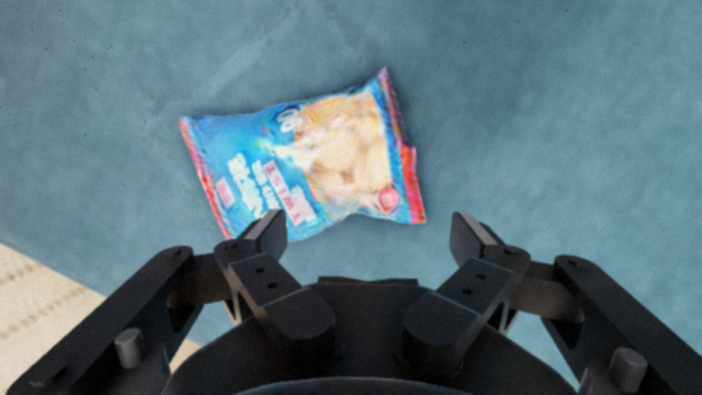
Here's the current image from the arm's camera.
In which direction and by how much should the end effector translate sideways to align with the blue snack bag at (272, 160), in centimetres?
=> 6.9 centimetres to the left
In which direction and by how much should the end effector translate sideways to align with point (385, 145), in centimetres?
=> 1.3 centimetres to the right
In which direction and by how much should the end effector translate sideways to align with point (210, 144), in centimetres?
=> 12.4 centimetres to the left
